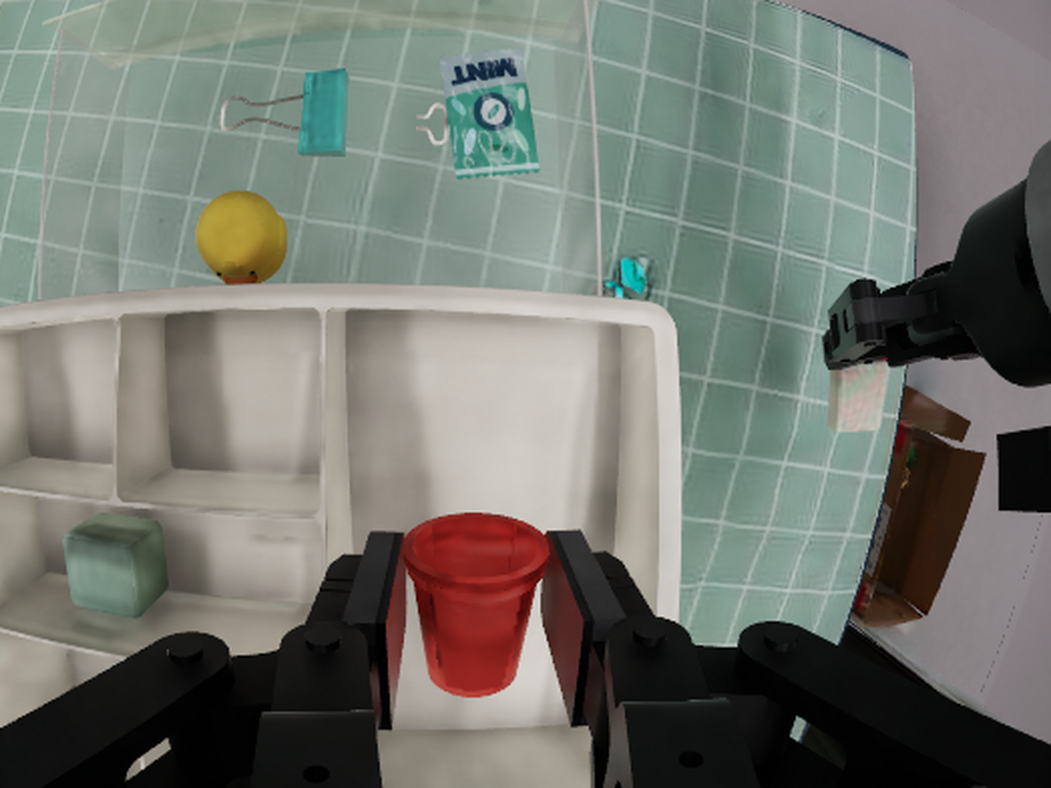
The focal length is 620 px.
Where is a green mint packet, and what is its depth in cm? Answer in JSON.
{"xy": [475, 99], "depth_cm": 23.0}
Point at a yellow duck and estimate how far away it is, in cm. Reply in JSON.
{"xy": [236, 238], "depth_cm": 20.8}
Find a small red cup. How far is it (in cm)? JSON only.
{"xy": [483, 579], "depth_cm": 10.4}
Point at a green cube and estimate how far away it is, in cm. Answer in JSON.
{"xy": [121, 567], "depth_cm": 15.6}
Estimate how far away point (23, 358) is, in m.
0.180
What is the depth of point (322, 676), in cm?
6.8
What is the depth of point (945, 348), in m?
0.198
